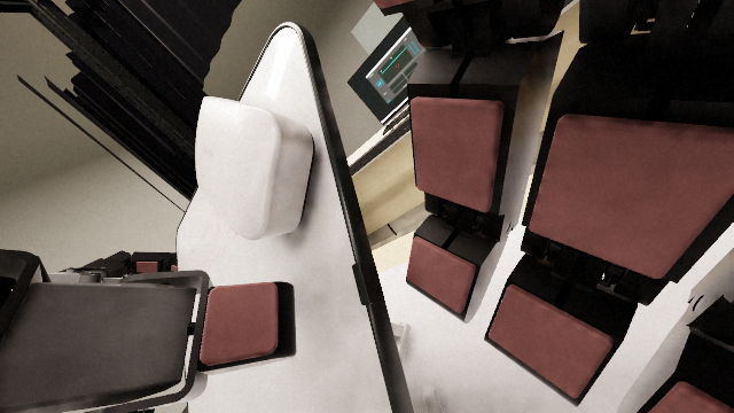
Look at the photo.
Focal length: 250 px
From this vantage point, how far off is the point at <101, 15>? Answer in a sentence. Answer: It's about 1200 millimeters away.
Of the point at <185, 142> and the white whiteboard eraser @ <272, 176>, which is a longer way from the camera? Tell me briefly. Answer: Looks like the point at <185, 142>.
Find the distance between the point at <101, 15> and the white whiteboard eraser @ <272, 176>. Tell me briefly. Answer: About 1891 millimeters, straight-line.
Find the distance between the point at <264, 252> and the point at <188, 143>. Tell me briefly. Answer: Around 1523 millimeters.
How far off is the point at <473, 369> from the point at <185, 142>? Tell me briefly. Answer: Close to 1635 millimeters.
